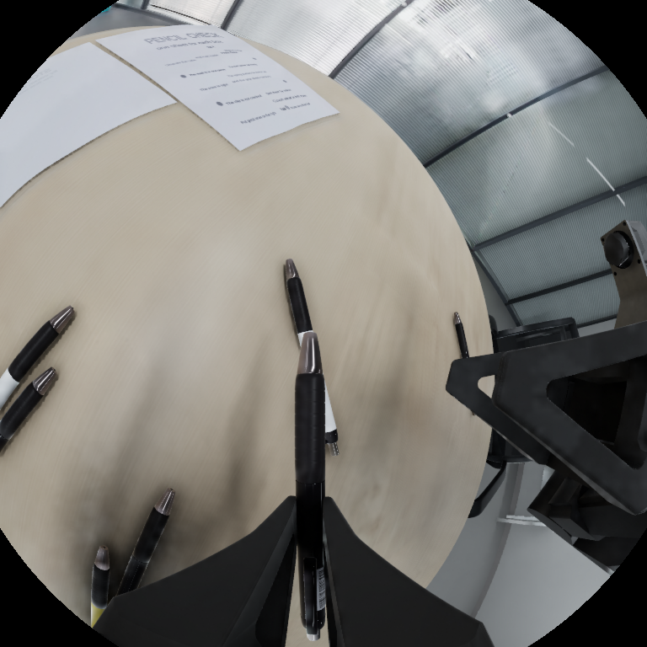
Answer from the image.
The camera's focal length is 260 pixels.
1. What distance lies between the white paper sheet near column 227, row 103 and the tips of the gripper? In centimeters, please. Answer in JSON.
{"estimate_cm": 32}
